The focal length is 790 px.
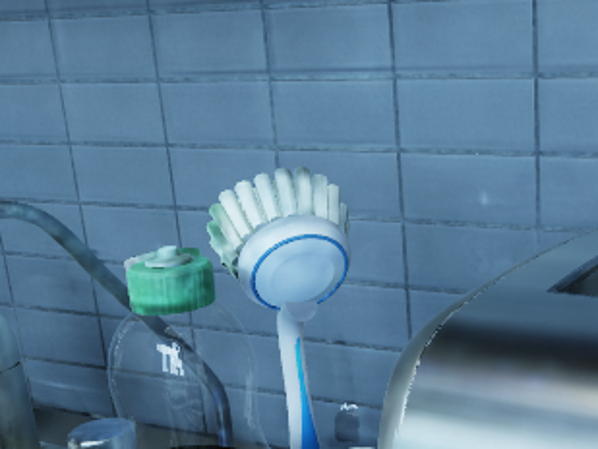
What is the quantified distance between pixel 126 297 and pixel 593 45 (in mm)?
298

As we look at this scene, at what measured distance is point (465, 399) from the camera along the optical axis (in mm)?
249

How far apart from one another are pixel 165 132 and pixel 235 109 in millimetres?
69

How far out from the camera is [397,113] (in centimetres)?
53.3

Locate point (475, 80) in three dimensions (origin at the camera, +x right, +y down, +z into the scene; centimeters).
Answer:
(11.3, -9.1, 49.5)

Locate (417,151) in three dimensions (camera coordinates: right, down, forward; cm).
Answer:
(8.2, -4.8, 53.0)

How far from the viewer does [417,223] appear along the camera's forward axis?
1.773 ft

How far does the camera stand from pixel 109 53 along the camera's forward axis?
67.1 centimetres

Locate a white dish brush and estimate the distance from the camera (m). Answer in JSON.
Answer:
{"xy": [273, 256], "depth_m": 0.342}

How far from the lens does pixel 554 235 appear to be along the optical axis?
1.579 feet

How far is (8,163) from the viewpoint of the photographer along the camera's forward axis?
0.76 meters

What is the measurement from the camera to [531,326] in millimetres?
259

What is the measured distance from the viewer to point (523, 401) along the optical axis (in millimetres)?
236
